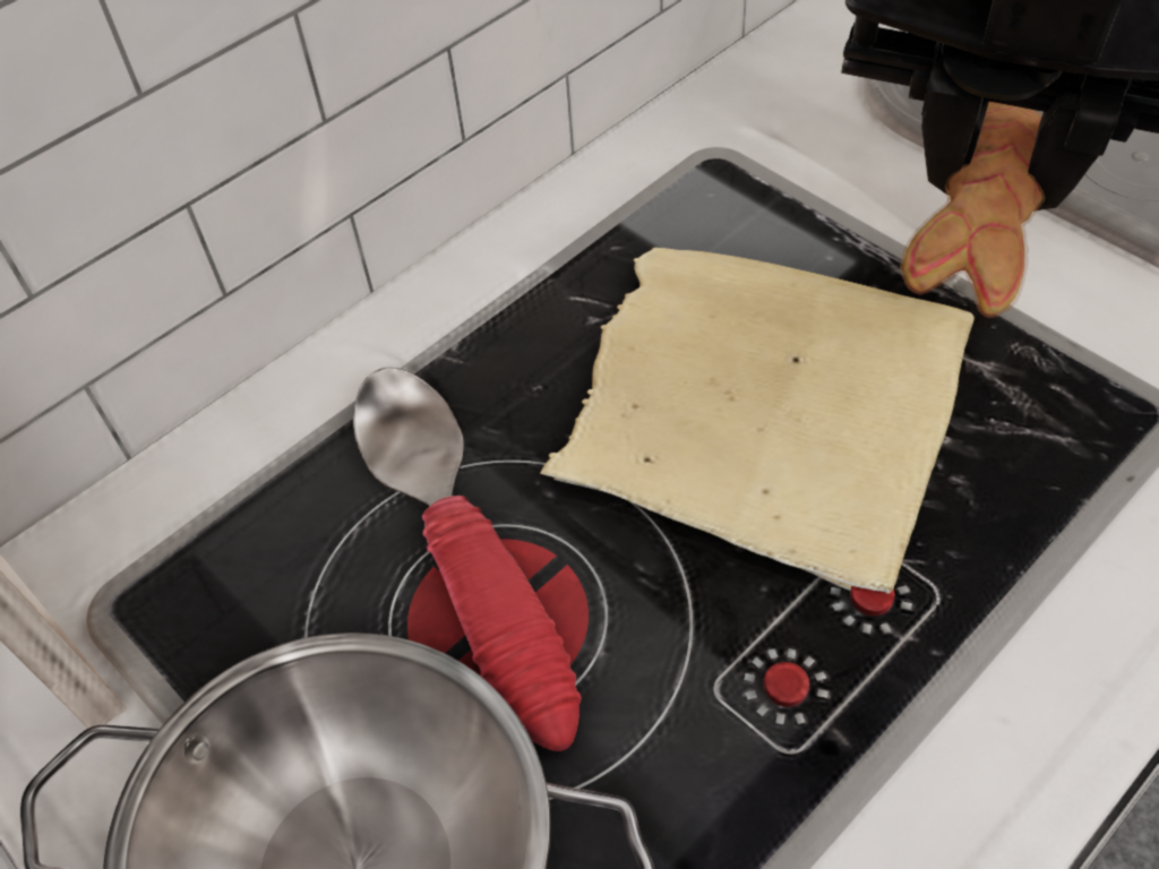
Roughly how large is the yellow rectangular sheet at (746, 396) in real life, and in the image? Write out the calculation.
Real span ≈ 10.8 cm
Endpoints: (600, 347), (935, 460)
Span in the image = √((935 − 600)² + (460 − 347)²) = 354 px
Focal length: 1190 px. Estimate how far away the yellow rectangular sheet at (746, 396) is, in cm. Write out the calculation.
Distance from the camera = focal length × real span ÷ span in the image = 1190 × 10.8 ÷ 354 = 36.3 cm
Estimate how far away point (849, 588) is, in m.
0.329
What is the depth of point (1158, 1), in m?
0.297
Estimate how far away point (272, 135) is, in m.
0.346
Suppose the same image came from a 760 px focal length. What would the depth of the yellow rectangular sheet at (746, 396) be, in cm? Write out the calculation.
Distance from the camera = focal length × real span ÷ span in the image = 760 × 10.8 ÷ 354 = 23.2 cm
